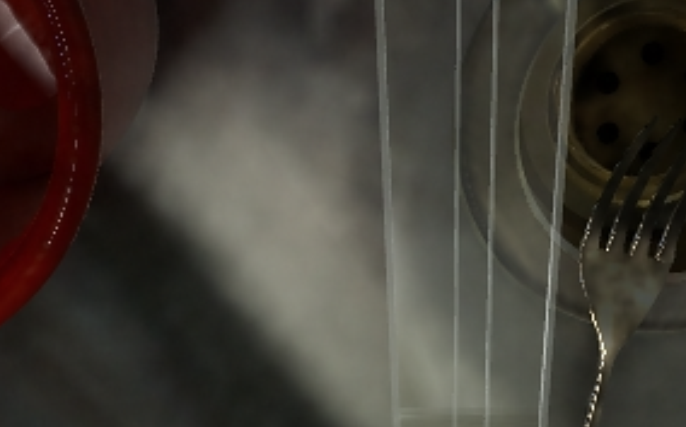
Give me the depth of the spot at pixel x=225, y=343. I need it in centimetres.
around 23 cm
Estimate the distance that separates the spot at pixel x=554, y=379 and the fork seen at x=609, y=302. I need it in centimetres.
around 3 cm
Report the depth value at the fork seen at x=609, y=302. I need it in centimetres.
around 23 cm
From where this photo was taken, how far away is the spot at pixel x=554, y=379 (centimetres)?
around 24 cm
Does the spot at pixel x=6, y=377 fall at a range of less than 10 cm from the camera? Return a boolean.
false
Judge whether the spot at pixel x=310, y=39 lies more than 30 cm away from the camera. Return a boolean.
false
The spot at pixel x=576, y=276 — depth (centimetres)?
around 23 cm
